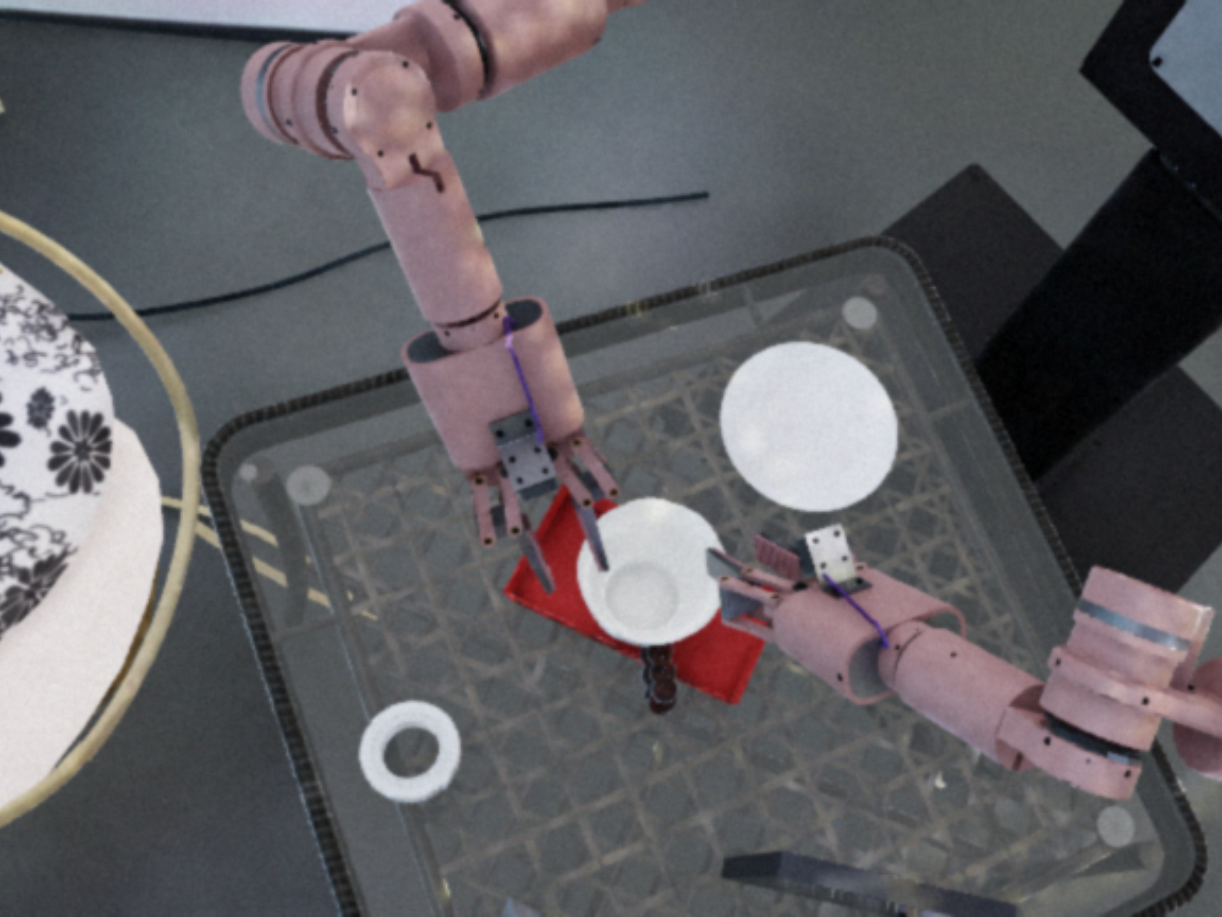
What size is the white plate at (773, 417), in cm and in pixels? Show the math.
Actual size ≈ 15.3 cm
Opposite edges: (721, 426), (897, 426)
Apparent size = 897 − 721 = 176 px
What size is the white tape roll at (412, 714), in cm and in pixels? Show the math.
Actual size ≈ 7.0 cm
Opposite edges: (410, 700), (410, 801)
Apparent size = 801 − 700 = 101 px
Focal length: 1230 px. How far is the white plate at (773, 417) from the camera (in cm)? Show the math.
Depth = focal length × actual size / apparent size = 1230 × 15.3 / 176 = 106.9 cm
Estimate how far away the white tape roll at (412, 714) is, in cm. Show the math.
Depth = focal length × actual size / apparent size = 1230 × 7.0 / 101 = 85.2 cm
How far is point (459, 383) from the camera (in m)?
0.721
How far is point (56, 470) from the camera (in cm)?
108.7
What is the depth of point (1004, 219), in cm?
160.3
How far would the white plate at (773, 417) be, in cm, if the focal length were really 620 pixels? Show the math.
Depth = focal length × actual size / apparent size = 620 × 15.3 / 176 = 53.9 cm
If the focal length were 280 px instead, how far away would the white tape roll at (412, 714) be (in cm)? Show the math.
Depth = focal length × actual size / apparent size = 280 × 7.0 / 101 = 19.4 cm
